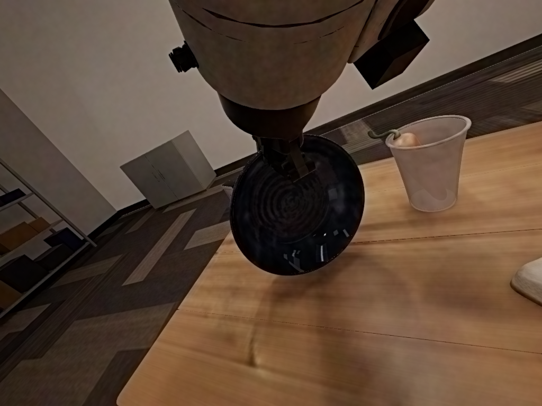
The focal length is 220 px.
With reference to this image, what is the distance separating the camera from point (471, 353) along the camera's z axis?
20.9 centimetres

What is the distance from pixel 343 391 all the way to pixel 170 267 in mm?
1681

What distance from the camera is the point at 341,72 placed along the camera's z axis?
0.11 meters

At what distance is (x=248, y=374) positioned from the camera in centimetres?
28.2

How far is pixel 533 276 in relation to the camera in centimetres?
21.6

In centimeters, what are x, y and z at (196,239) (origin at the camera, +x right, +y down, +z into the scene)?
(-64.0, 31.0, 185.6)

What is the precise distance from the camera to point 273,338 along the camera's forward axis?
1.006 feet

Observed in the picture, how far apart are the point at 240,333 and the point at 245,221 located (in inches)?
6.93

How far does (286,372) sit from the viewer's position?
0.867 ft

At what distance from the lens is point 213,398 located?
0.906 feet

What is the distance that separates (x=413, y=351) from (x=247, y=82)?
0.30 meters

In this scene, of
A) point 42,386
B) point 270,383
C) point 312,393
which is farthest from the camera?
point 42,386

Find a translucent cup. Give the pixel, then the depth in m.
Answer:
(426, 162), 0.311 m

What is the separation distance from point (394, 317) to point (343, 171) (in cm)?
20.0

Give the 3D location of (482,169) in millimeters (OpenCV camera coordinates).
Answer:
(384, -61, 393)

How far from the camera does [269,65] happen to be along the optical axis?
3.26 inches

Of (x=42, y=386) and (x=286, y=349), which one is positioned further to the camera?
(x=42, y=386)

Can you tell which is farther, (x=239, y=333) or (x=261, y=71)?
(x=239, y=333)
